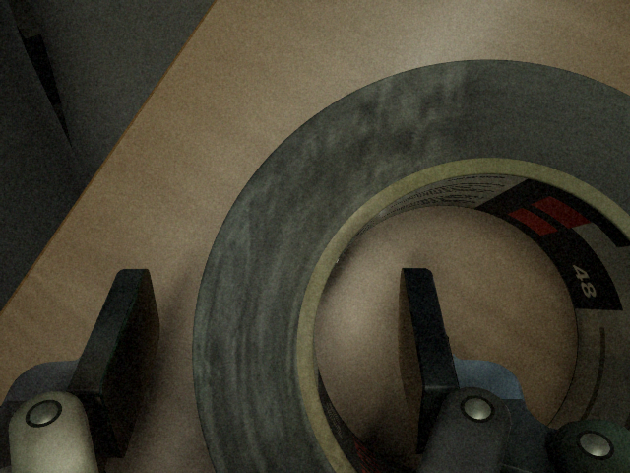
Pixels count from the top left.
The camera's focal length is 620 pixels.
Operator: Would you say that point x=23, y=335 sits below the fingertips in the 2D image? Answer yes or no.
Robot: Yes.
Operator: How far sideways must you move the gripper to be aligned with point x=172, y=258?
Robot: Left by 3.2 cm.
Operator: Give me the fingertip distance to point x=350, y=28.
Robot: Approximately 8.7 cm.
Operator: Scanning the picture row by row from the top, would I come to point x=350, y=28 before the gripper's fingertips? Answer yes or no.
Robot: Yes.
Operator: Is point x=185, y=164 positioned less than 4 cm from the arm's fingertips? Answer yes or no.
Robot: No.
